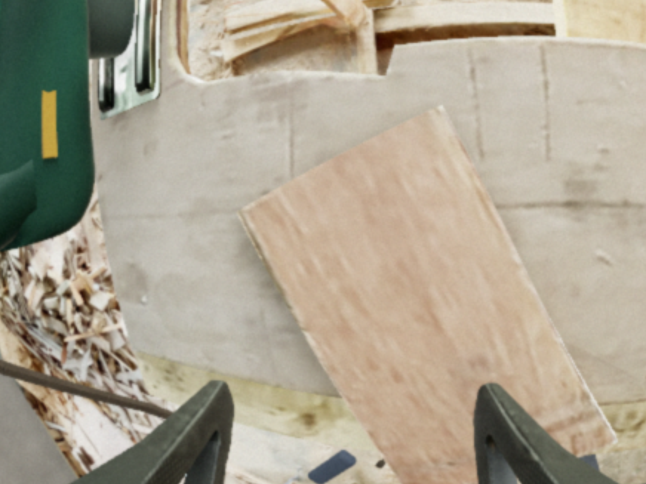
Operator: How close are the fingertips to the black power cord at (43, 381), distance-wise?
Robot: The straight-line distance between the gripper tips and the black power cord at (43, 381) is 16.7 cm.
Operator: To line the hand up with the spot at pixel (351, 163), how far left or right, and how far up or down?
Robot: To face the spot at pixel (351, 163) head-on, the hand should translate 0.2 cm to the left and 4.5 cm up.
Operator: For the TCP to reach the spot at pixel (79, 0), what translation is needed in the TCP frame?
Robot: In the end effector's own frame, reaching the spot at pixel (79, 0) takes a move of 14.4 cm to the left, 14.3 cm up and 9.5 cm forward.
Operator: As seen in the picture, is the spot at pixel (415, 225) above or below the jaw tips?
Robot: In the picture, the spot at pixel (415, 225) is above the jaw tips.
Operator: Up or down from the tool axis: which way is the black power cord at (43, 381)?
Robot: In the gripper frame, pointing straight at the black power cord at (43, 381) requires the gripper to move down.
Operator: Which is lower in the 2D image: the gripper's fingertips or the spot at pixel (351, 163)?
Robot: The gripper's fingertips are lower in the 2D image.
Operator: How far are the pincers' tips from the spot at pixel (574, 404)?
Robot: From the end effector fingertips to the spot at pixel (574, 404) it is 12.7 cm.
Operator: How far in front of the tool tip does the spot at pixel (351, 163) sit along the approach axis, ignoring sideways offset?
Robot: Only counting the approach direction, the spot at pixel (351, 163) is forward of the fingertip plane by 8.4 cm.
